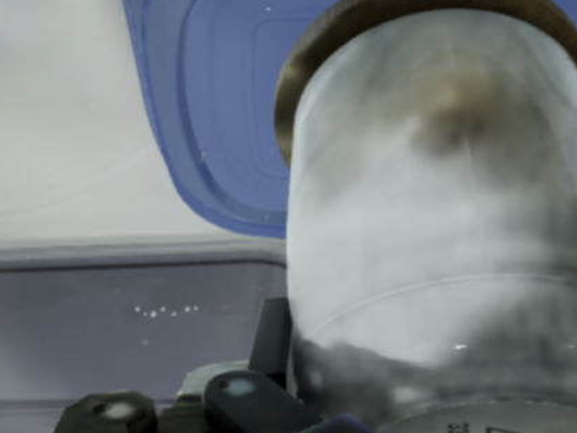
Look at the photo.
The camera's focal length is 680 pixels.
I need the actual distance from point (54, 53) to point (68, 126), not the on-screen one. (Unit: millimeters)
~27 millimeters

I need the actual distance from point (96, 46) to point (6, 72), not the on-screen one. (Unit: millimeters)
~28 millimeters

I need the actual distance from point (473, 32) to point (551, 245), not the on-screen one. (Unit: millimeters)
~59 millimeters

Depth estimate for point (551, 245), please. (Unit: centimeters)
~11.6 centimeters

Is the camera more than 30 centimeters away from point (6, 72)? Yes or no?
no

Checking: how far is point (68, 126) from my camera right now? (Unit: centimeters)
~21.2 centimeters

